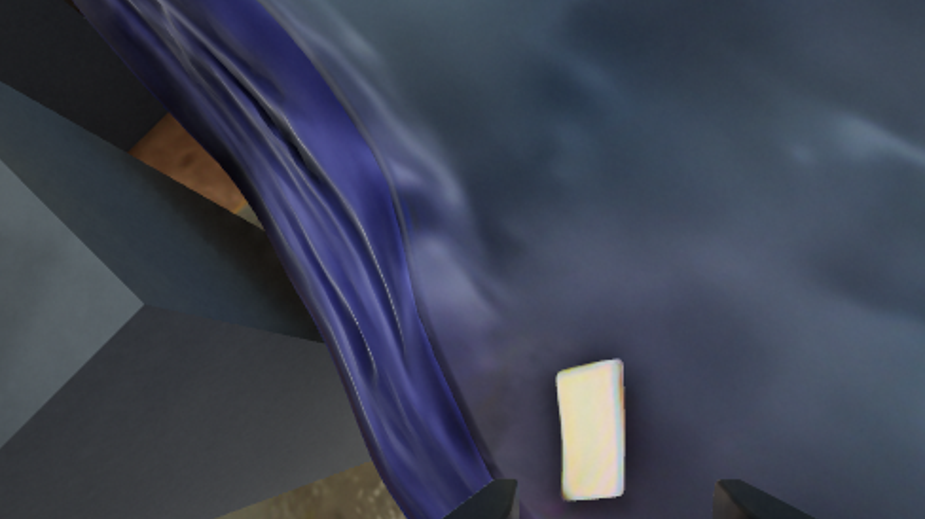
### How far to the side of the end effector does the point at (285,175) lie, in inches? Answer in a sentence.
The left/right displacement of the point at (285,175) relative to the tool tip is 4.0 inches to the left.

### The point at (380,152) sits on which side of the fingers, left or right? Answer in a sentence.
Relative to the gripper, the point at (380,152) is on the left.

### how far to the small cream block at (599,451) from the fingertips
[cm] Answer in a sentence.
Measured at the fingertips, my distance to the small cream block at (599,451) is 4.4 centimeters.

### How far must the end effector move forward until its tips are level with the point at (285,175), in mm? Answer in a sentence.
The forward offset of the point at (285,175) from the gripper's fingertips along the gripper's axis is 120 millimeters.

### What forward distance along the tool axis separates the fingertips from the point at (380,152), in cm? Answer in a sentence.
Depth-wise, along the approach, the point at (380,152) lies in front of the fingers by 7.4 centimeters.

